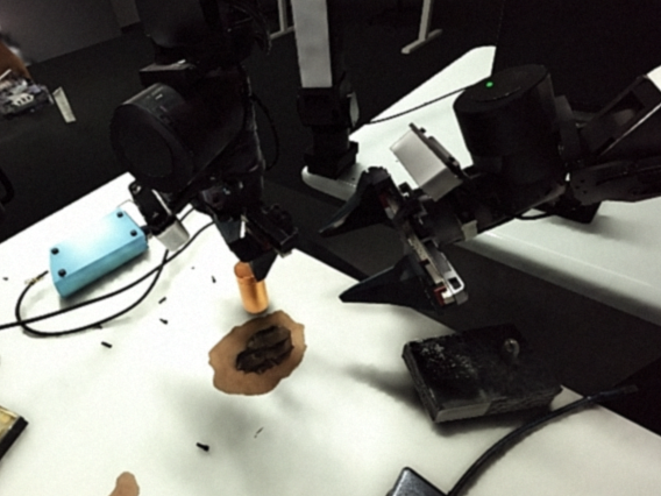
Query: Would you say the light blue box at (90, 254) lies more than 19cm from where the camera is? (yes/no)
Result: Yes
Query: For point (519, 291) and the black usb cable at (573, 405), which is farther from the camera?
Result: Point (519, 291)
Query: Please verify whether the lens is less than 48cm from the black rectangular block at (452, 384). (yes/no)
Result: Yes
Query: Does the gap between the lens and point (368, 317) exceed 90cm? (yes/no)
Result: No
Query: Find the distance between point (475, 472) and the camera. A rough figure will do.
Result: Roughly 32cm
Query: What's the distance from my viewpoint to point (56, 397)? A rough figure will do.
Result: Roughly 33cm
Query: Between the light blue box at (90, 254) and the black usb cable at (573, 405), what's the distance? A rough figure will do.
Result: Roughly 55cm
